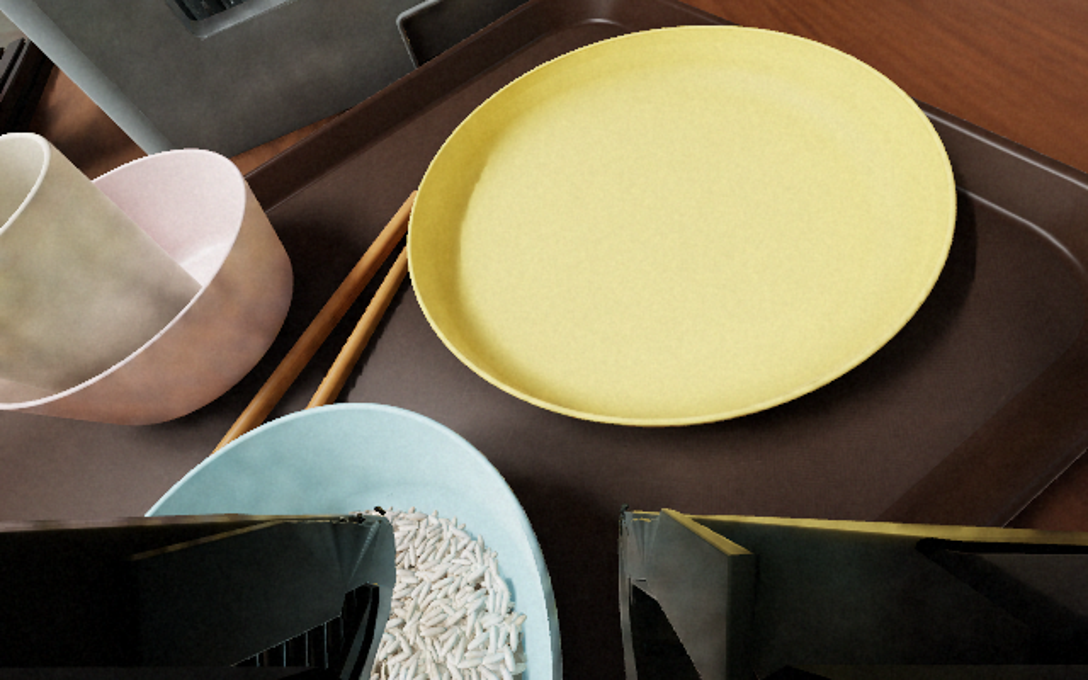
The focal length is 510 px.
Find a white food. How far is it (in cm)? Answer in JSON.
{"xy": [456, 640], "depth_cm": 13.3}
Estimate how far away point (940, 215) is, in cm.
15.6
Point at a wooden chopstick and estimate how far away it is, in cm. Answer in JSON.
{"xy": [272, 396], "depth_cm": 19.7}
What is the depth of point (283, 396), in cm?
20.3
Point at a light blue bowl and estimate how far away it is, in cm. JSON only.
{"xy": [352, 470], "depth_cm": 15.6}
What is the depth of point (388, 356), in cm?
20.1
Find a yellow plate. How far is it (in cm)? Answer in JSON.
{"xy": [760, 274], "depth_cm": 17.9}
